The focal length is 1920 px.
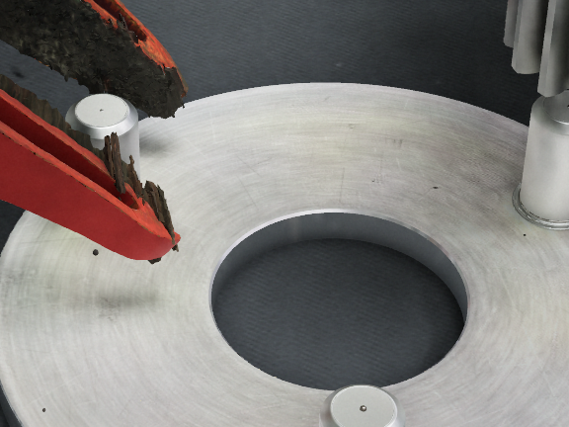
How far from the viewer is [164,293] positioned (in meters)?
0.378

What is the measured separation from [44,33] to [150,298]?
0.190 ft

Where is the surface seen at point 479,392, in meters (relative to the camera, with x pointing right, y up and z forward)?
(0.036, -0.033, 0.359)

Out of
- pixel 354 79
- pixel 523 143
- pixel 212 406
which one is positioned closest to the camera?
pixel 212 406

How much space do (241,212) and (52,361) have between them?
0.183ft

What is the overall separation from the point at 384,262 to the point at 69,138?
8.0cm

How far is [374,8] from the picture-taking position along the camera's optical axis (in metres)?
0.465

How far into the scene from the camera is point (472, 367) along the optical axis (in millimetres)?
364

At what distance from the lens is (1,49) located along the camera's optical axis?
44.9cm

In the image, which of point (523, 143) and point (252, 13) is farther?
point (252, 13)

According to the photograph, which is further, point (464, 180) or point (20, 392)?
point (464, 180)

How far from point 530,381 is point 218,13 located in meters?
0.142

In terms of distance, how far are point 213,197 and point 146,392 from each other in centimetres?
5.7

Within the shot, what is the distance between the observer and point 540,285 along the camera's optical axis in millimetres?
382

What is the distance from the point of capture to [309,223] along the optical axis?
399mm

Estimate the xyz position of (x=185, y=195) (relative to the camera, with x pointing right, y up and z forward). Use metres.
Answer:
(-0.021, 0.004, 0.400)

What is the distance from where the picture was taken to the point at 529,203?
39.5 cm

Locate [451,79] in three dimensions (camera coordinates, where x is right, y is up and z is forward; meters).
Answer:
(0.039, 0.031, 0.444)

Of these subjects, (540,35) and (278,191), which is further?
(278,191)

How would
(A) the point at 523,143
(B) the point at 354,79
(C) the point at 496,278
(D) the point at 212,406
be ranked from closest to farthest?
1. (D) the point at 212,406
2. (C) the point at 496,278
3. (A) the point at 523,143
4. (B) the point at 354,79

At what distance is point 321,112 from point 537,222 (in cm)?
5.7

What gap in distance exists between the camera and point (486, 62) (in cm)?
44.9

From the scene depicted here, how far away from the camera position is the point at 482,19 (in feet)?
1.517
